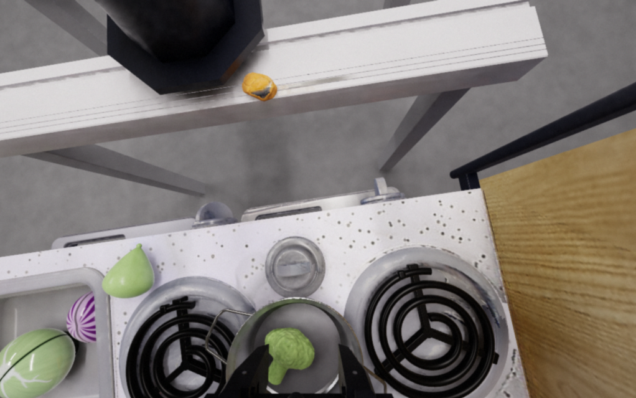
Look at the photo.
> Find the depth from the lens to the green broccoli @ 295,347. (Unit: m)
0.172 metres
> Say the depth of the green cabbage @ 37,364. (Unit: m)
0.246 metres
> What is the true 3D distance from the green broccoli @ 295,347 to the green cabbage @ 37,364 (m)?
0.292 metres
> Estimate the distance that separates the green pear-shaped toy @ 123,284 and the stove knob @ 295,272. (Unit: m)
0.138 metres
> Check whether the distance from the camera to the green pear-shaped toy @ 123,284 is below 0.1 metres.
no
